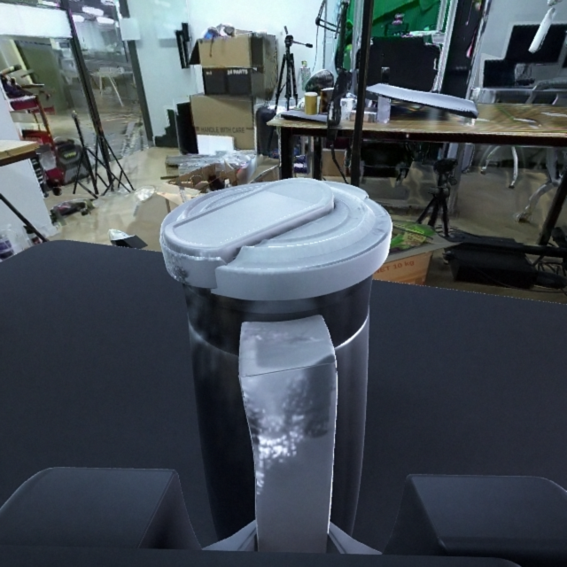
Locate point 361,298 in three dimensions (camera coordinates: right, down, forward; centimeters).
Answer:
(2.8, 0.5, 13.0)

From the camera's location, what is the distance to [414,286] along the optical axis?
0.522 m

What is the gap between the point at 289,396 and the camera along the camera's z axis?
97 mm

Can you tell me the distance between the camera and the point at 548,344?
0.415 m

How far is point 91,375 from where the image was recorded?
38.4 centimetres

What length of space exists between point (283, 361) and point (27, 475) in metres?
0.313

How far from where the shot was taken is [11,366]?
0.398 meters

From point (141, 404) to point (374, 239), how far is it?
0.317m

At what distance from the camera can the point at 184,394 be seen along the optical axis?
360 millimetres

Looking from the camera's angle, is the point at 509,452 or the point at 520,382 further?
the point at 520,382

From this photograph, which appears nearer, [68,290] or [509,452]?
[509,452]

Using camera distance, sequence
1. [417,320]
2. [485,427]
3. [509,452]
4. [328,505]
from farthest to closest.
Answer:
[417,320]
[485,427]
[509,452]
[328,505]

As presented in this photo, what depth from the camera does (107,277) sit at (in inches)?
21.94

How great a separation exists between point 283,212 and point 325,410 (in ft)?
0.223

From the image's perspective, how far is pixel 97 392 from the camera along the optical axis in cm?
36.4

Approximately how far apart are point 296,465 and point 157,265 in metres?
0.539

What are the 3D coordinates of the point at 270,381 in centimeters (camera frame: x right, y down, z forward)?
(-0.3, 2.7, 9.8)
